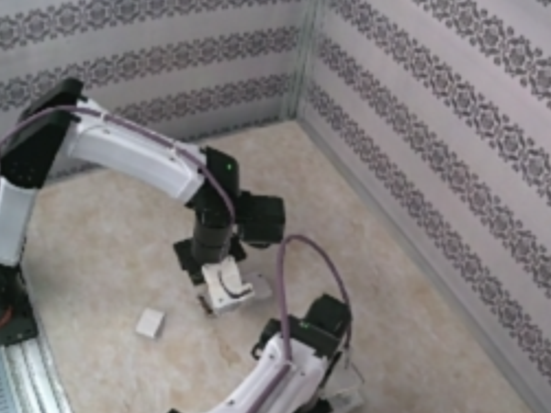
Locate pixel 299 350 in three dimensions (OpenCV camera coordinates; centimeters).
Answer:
(2.3, 14.0, 49.6)

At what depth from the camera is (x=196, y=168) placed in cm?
64.2

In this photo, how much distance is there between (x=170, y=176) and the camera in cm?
63.6

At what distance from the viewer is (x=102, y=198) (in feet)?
3.42

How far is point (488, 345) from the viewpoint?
0.93m

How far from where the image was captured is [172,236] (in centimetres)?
100.0

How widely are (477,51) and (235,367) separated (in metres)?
0.66

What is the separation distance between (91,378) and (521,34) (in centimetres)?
86.4

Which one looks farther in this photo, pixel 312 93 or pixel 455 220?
pixel 312 93

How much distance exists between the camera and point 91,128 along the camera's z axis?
57.4 centimetres

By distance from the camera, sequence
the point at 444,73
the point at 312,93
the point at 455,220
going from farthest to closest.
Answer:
the point at 312,93 > the point at 455,220 > the point at 444,73

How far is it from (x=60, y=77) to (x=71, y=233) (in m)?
0.31

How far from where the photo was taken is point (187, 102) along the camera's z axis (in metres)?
1.18

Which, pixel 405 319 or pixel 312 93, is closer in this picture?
pixel 405 319

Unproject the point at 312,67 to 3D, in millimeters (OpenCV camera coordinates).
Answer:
(86, -334, 1220)

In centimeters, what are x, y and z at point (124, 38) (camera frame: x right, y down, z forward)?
(-30.4, -33.5, 97.9)

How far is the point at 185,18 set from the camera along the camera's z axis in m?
1.02

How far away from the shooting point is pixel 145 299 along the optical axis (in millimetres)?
894

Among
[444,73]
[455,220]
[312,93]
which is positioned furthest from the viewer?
[312,93]

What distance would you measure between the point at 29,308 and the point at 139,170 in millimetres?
399

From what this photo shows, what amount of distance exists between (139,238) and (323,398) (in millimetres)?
500

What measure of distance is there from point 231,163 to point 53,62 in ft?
1.65
